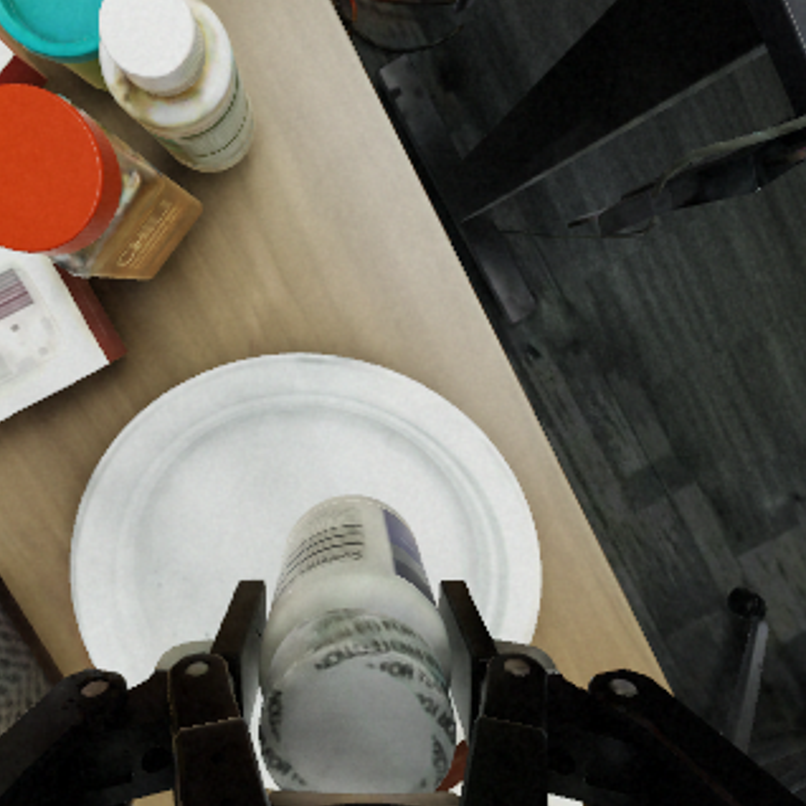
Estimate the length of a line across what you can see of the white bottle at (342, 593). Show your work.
Actual size ~ 3.9 cm
Edges: (273, 597), (430, 588)
Size in the image = sqrt((430 - 273)**2 + (597 - 588)**2) = 157 px
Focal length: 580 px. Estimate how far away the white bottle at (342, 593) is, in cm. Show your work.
Distance = focal length * actual size / size in the image = 580 * 3.9 / 157 = 14.4 cm
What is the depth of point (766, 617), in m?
1.46
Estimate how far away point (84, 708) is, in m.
0.10
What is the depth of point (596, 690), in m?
0.11
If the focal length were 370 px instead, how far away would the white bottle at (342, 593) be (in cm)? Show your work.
Distance = focal length * actual size / size in the image = 370 * 3.9 / 157 = 9.2 cm
